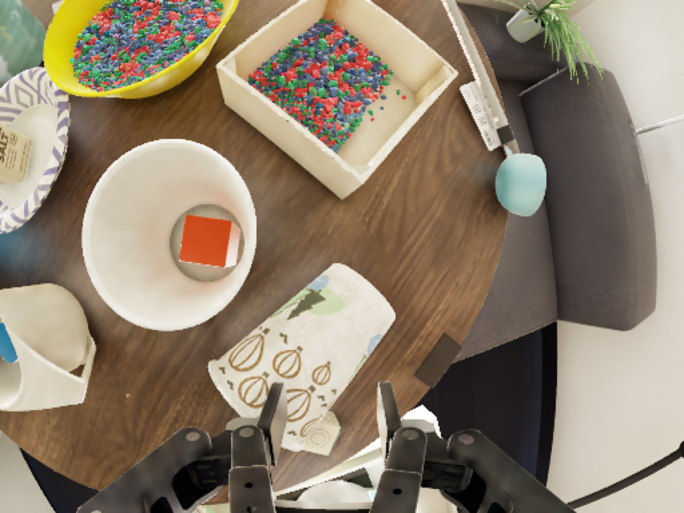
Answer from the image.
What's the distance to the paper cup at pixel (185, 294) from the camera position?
Maybe 0.188 m.

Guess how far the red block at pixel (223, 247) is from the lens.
It's roughly 0.181 m from the lens.

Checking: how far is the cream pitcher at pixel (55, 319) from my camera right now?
It's 0.168 m away.

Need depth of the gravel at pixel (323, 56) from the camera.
Around 0.250 m.

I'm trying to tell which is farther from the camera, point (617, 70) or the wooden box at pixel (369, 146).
Point (617, 70), by depth.

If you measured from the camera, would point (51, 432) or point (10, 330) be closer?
Point (10, 330) is closer.

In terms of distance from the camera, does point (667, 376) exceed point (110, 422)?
Yes

